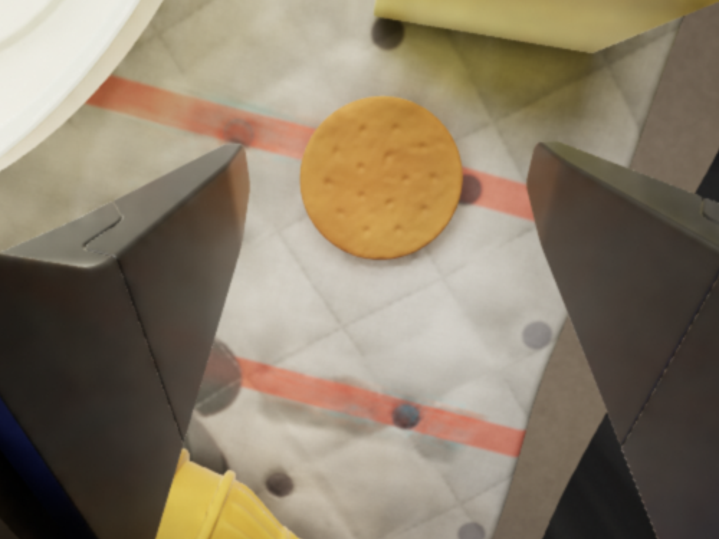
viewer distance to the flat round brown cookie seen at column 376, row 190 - 13 cm
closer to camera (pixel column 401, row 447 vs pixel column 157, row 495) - pixel column 157, row 495
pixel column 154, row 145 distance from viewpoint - 14 cm
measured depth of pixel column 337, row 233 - 14 cm
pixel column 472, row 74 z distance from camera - 13 cm
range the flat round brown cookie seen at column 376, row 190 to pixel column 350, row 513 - 10 cm
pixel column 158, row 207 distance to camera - 7 cm
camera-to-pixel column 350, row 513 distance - 16 cm
